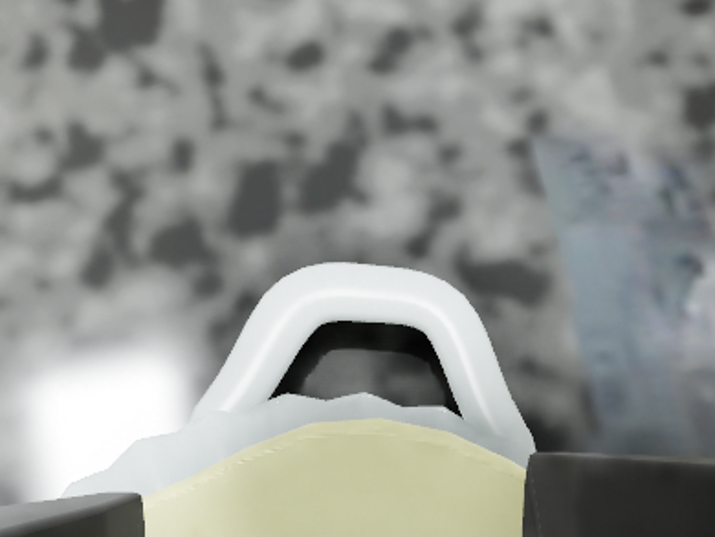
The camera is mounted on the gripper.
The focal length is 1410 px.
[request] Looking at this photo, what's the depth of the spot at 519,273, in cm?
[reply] About 15.1cm
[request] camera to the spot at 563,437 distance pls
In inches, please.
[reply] About 5.8in
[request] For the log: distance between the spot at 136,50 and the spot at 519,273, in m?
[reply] About 0.048m
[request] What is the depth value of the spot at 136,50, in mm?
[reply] About 154mm
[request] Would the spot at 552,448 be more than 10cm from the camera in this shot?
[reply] Yes
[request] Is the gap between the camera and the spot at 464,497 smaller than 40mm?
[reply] No
